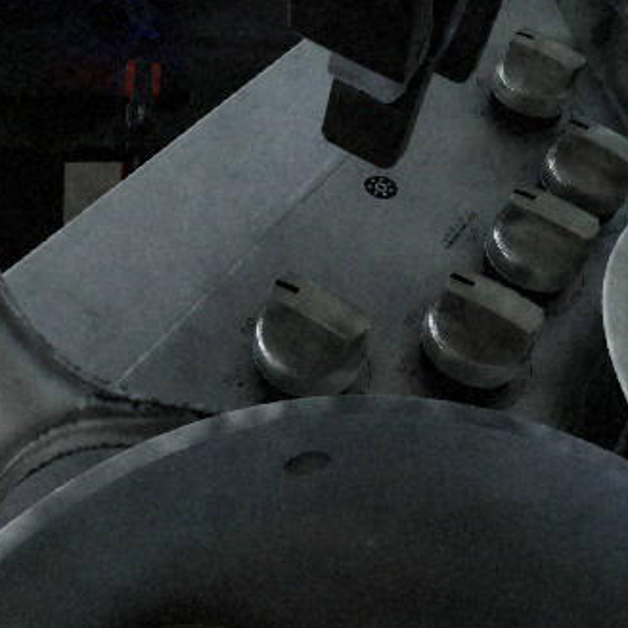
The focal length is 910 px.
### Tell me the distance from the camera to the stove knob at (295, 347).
33.6 cm

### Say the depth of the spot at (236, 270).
38.5 cm

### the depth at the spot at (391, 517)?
21.8 cm

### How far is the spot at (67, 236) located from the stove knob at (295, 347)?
11.8 cm

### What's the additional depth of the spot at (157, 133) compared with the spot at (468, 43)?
45.0 cm

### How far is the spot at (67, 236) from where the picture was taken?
38.4 cm

